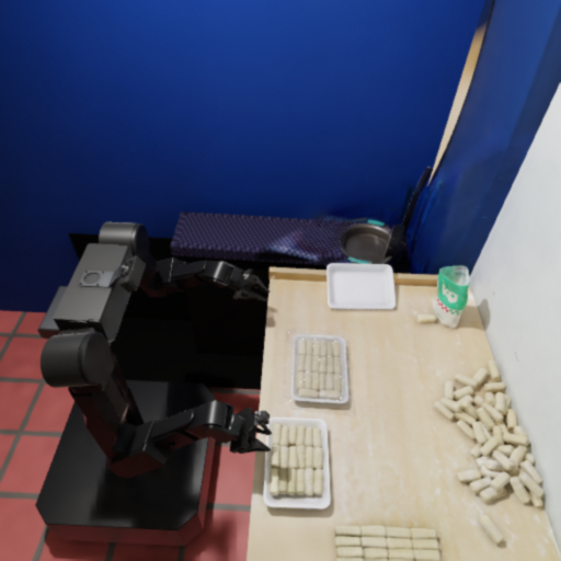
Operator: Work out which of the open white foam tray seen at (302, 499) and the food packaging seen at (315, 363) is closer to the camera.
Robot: open white foam tray
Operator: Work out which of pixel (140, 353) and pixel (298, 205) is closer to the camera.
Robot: pixel (298, 205)
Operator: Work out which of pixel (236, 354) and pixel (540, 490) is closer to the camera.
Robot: pixel (540, 490)
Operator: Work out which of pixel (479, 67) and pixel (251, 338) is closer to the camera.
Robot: pixel (479, 67)
